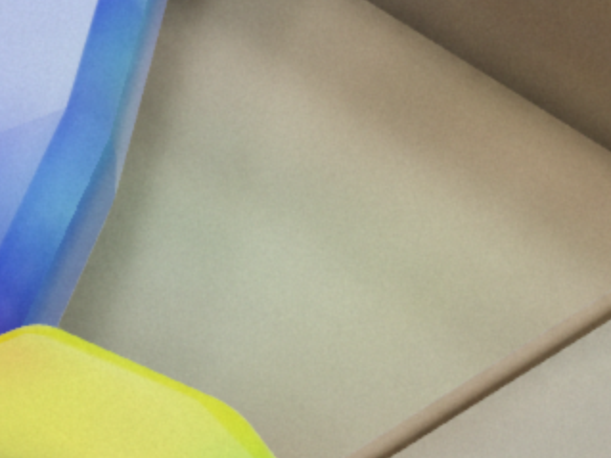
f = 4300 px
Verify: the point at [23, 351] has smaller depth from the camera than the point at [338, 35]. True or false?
True

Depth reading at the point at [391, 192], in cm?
54.4 centimeters

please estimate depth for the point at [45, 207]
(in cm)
50.8 centimeters

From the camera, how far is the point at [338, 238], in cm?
53.6 centimeters

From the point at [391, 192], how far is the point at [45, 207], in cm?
5.5 centimeters

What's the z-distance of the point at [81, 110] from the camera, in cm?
52.3 centimeters

